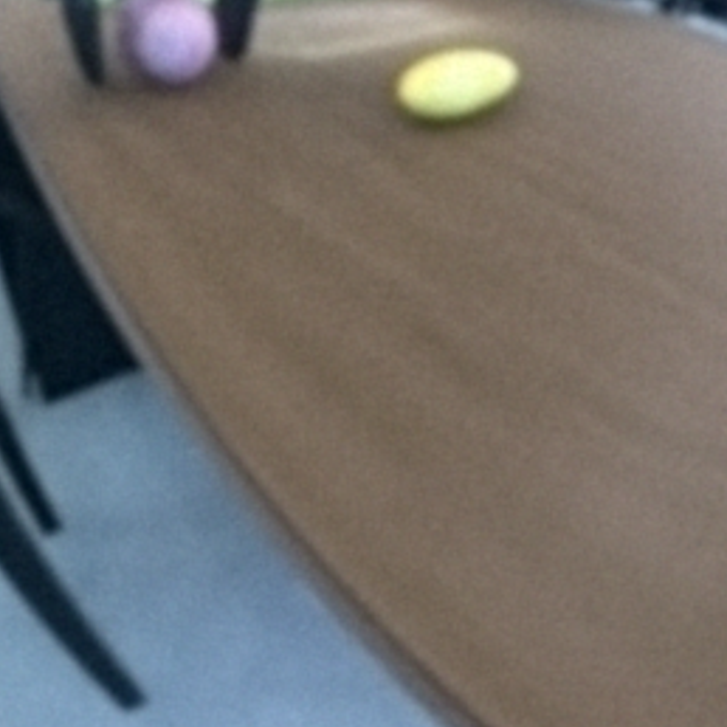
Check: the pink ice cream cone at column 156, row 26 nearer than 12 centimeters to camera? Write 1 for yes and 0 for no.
0
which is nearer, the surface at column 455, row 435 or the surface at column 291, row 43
The surface at column 455, row 435
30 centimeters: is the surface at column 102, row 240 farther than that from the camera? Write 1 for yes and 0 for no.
0
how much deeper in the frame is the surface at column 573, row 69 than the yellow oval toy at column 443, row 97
7.4 centimeters
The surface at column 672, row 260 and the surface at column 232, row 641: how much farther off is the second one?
63.7 centimeters
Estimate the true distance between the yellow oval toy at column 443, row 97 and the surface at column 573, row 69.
11.8 centimeters
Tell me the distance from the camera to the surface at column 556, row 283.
16.1 centimeters
